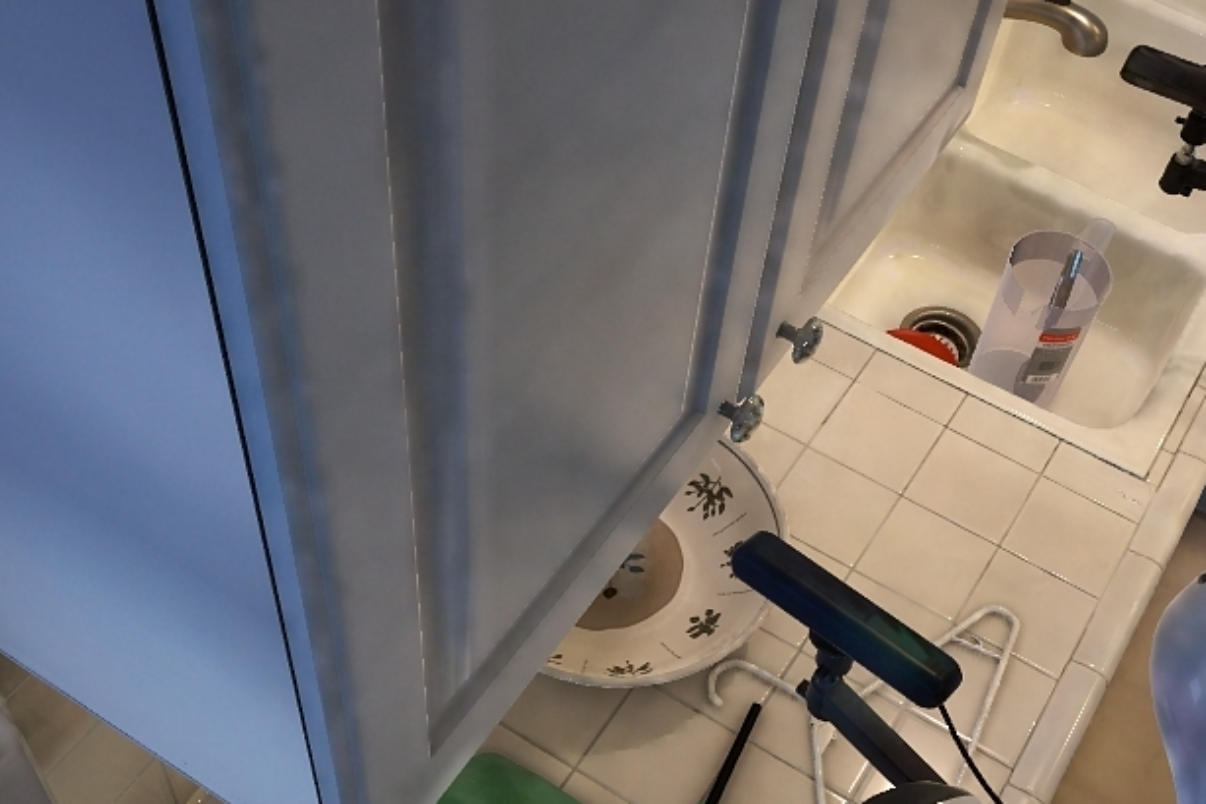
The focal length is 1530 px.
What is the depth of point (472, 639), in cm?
74.1
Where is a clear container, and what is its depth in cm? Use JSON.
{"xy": [1026, 333], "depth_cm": 180.8}
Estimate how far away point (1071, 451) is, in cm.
163.6
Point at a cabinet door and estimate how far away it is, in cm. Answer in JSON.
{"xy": [446, 289], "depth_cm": 53.7}
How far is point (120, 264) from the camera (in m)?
0.46
